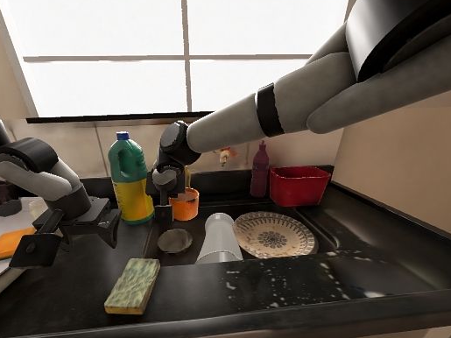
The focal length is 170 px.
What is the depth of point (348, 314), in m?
0.284
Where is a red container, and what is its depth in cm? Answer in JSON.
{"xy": [301, 183], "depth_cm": 60.4}
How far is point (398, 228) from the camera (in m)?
0.513
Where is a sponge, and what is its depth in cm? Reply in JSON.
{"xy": [128, 285], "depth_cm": 34.5}
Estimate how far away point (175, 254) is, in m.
0.614
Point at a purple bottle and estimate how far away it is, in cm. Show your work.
Pixel: (257, 186)
Endpoints: (256, 196), (262, 151)
Size in the image = sqrt((262 - 256)^2 + (196 - 151)^2) = 45 px
Real size: about 18.7 cm
Depth = focal length * real size / size in the image = 170 * 18.7 / 45 = 70.6 cm
